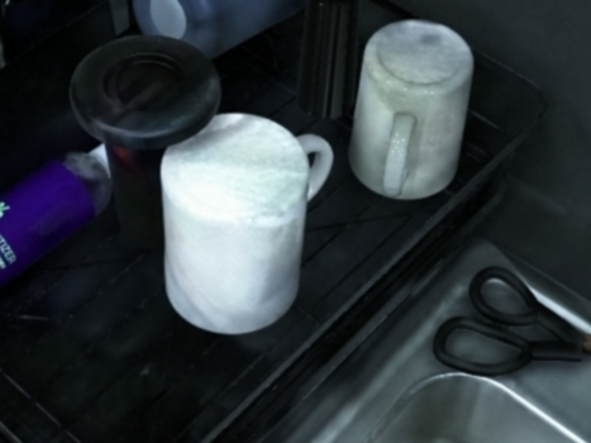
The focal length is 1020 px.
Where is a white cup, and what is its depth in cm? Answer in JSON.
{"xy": [220, 185], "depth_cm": 56.8}
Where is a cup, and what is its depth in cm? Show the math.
Location: (427, 98)
Edge pixels: (397, 198), (425, 20)
Size in the image = sqrt((425 - 397)^2 + (198 - 20)^2) = 180 px
True size ≈ 12.2 cm
Distance = focal length * true size / size in the image = 1020 * 12.2 / 180 = 69.1 cm
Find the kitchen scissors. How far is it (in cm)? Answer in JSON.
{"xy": [562, 351], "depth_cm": 68.0}
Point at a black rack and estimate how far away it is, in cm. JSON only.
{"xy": [366, 286], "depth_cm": 57.5}
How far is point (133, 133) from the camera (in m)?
0.567
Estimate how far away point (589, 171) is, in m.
0.738
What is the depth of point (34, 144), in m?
0.669
